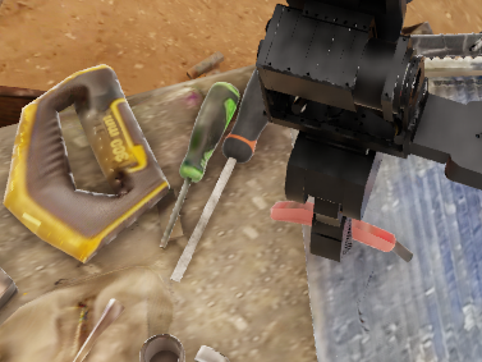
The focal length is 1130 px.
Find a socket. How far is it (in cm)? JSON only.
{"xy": [169, 358], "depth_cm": 93.8}
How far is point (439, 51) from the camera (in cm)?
104.9
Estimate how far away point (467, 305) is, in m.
0.944
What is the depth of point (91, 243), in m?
0.971
